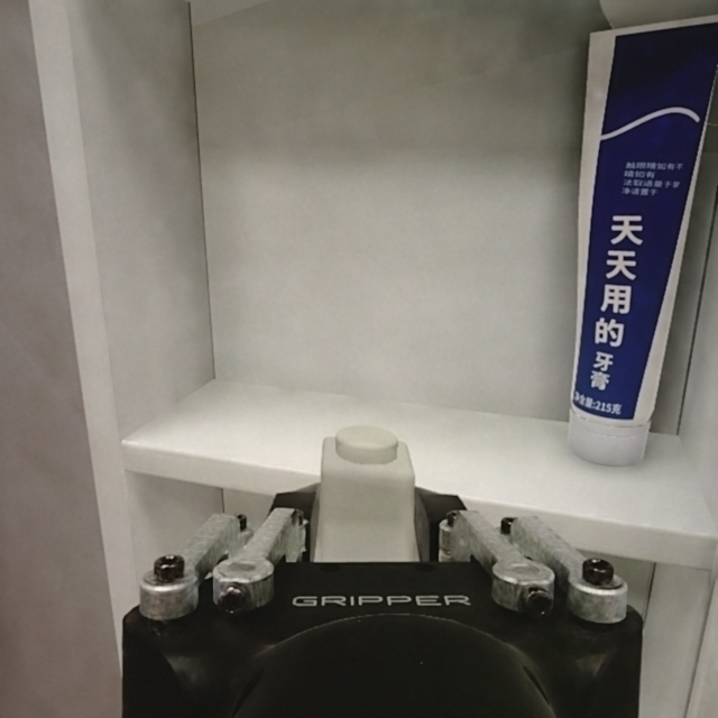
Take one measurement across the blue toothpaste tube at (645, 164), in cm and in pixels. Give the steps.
True size ≈ 16.1 cm
Endpoints: (627, 426), (655, 23)
Size in pixels = √((655 − 627)² + (426 − 23)²) = 404 px
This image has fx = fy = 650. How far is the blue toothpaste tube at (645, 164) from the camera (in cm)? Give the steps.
Depth = focal length × true size ÷ size in pixels = 650 × 16.1 ÷ 404 = 25.9 cm
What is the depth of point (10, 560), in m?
0.529
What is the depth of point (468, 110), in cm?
30.8
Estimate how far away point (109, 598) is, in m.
0.509
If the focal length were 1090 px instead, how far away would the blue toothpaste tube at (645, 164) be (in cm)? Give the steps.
Depth = focal length × true size ÷ size in pixels = 1090 × 16.1 ÷ 404 = 43.4 cm
